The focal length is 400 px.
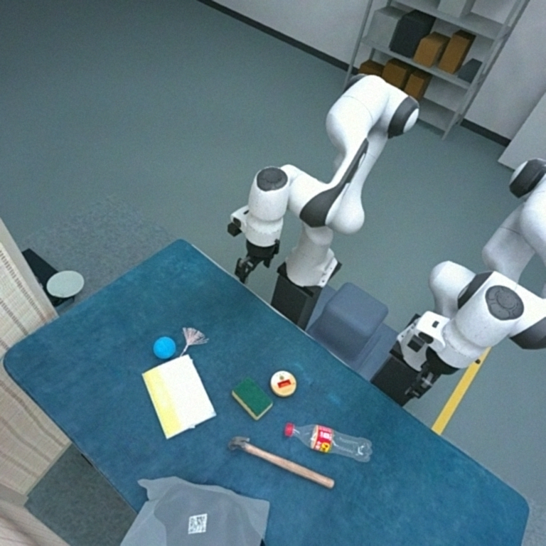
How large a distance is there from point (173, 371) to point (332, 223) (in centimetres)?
65.9

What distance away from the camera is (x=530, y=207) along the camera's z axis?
0.851 meters

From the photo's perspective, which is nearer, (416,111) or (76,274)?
(416,111)

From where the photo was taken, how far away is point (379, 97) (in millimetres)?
976

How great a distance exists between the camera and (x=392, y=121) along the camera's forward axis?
1.060 meters

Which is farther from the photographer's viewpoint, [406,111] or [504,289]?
[406,111]

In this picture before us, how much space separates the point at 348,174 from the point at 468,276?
45.9 cm

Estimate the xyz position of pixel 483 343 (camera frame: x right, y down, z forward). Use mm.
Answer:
(386, 130, 730)

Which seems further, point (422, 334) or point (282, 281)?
point (282, 281)

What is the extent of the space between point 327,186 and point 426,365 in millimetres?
456

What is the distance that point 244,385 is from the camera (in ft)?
3.875

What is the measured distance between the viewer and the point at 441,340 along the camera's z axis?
794mm

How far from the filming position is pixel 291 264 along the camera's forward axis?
146.8 cm

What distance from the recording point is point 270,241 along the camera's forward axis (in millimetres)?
958

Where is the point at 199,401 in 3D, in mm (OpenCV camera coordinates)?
(-213, 372, 1153)

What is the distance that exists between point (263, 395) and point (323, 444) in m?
0.215

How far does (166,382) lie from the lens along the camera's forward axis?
117.1cm
